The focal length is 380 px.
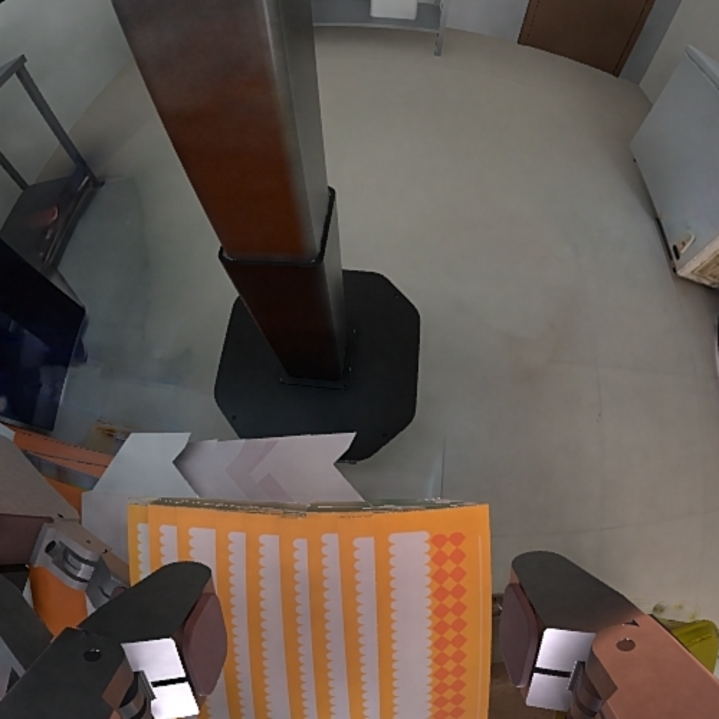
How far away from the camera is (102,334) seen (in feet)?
4.11

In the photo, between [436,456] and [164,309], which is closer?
[436,456]

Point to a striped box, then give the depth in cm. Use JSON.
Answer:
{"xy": [259, 575], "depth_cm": 15.3}

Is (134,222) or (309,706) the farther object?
(134,222)

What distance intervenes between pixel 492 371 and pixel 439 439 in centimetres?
29.5

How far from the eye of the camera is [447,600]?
0.488ft

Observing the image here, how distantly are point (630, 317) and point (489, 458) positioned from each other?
0.89 m

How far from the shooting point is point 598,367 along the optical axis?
123.9cm

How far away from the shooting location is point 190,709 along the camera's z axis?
0.07 meters

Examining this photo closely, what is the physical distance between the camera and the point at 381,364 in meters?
0.96

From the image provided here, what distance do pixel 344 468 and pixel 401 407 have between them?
32.4cm

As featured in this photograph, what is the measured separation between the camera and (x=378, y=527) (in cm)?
16.0

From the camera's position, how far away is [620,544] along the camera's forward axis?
1.03 meters

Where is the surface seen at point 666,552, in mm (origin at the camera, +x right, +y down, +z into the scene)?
(1181, 749, 1002)

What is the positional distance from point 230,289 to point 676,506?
75.59 inches

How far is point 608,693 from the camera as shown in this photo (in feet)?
0.15

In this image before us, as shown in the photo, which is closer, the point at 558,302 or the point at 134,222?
the point at 558,302

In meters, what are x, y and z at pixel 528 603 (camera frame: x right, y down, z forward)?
(0.049, 0.071, 0.088)
